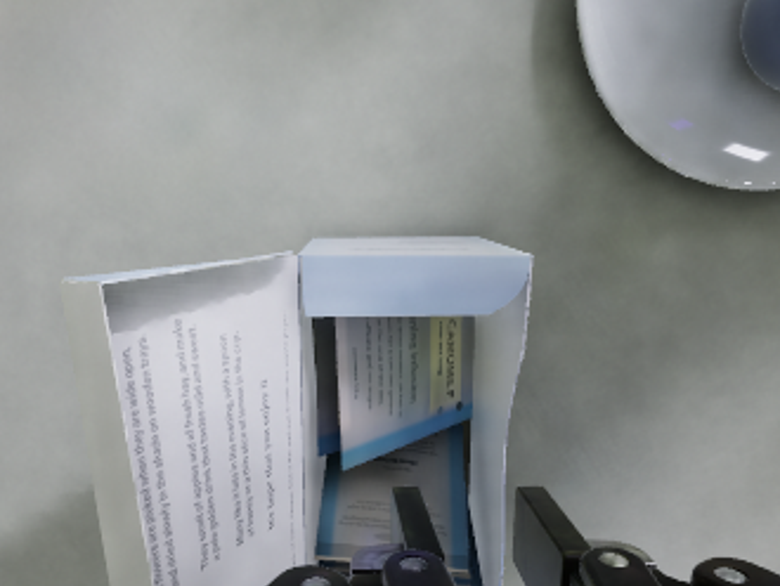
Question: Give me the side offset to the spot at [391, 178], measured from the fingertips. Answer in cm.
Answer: left 1.1 centimetres

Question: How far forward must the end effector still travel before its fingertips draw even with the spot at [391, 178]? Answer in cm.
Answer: 11.6 centimetres

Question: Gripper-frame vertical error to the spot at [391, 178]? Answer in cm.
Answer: up 9.1 centimetres

